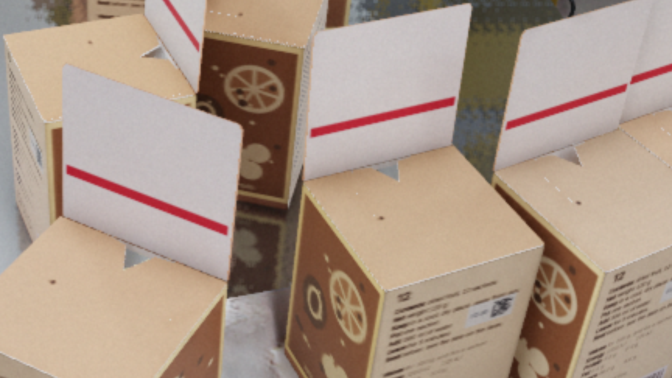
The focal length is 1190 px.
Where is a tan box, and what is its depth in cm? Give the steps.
Location: (420, 282)
Opposite edges: (298, 224), (544, 246)
Size in pixels = sqrt((544 - 298)^2 + (246 - 224)^2) = 247 px
Actual size: about 10.1 cm
Distance from the camera = focal length * actual size / size in pixels = 1190 * 10.1 / 247 = 48.7 cm
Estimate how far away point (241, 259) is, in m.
0.60
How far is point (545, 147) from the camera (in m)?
0.52
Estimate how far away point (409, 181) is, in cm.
49.5
